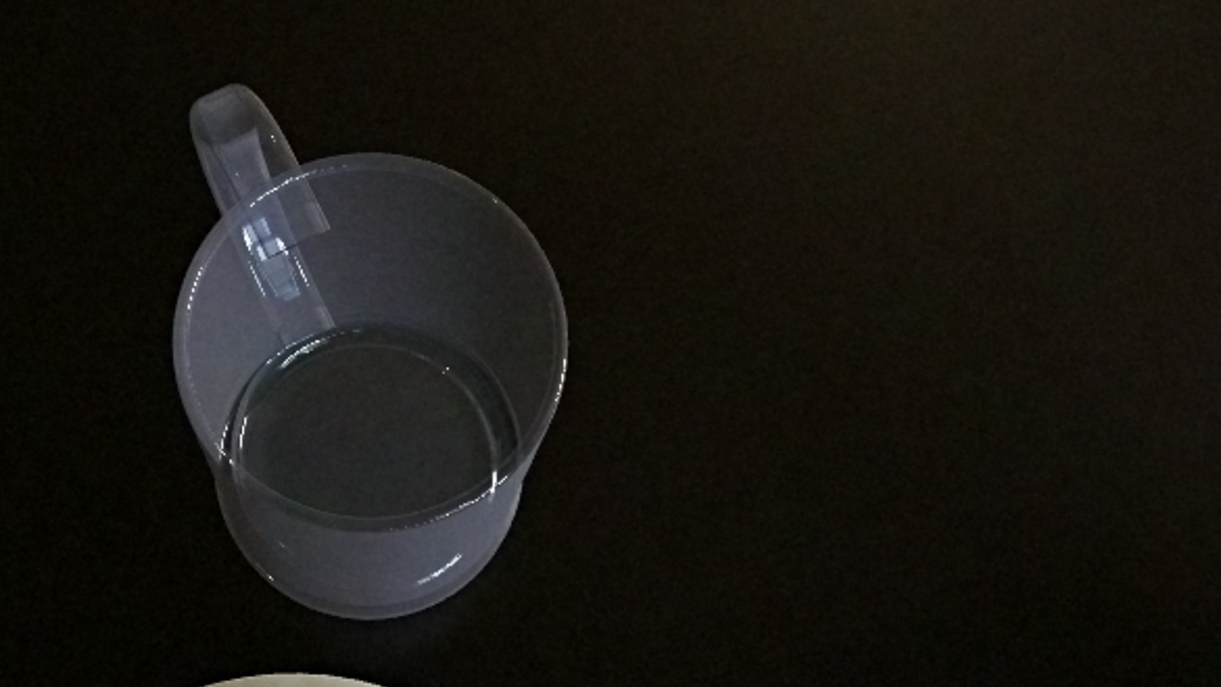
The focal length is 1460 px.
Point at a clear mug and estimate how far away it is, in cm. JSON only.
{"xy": [372, 335], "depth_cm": 45.5}
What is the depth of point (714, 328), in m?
0.477
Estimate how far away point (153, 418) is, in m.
0.464
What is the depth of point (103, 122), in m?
0.494
